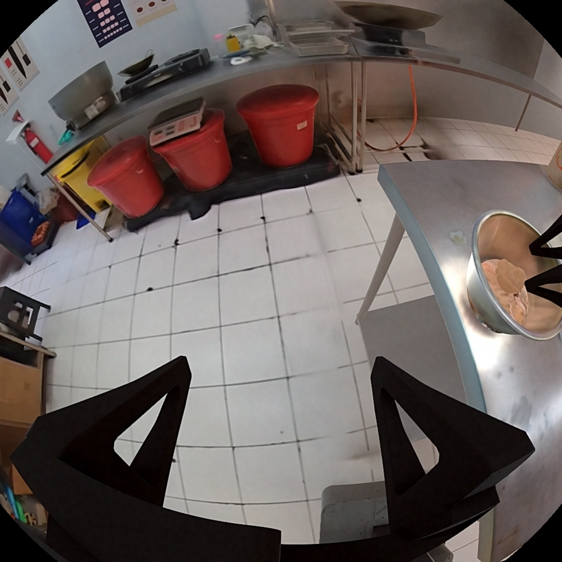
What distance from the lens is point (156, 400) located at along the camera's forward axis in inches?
3.08

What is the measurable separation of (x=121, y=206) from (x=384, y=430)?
184.1cm

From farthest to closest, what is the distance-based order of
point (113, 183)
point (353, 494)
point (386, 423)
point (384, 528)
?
point (113, 183)
point (353, 494)
point (384, 528)
point (386, 423)

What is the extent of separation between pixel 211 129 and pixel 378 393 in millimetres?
1448

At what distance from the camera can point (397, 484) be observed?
0.064 m

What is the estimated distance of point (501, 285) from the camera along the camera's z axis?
220 millimetres

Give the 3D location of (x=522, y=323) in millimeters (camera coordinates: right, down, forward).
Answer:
(325, 57, 215)

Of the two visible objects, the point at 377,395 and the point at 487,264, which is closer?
the point at 377,395

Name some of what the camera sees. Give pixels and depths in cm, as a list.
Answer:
- flat tan chicken (512,280): 21.3 cm
- red plastic bucket (287,130): 122.0 cm

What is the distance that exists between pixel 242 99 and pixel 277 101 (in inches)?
11.84

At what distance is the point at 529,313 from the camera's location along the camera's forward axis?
0.711 feet

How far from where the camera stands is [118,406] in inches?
2.23

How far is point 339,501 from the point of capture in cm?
59.1

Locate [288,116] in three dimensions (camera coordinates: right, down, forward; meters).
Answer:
(0.043, -0.888, 1.126)

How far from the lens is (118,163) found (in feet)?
3.780

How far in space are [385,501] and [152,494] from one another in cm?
93.3

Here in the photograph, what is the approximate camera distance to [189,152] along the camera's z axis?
3.962ft

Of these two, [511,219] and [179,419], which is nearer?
[179,419]
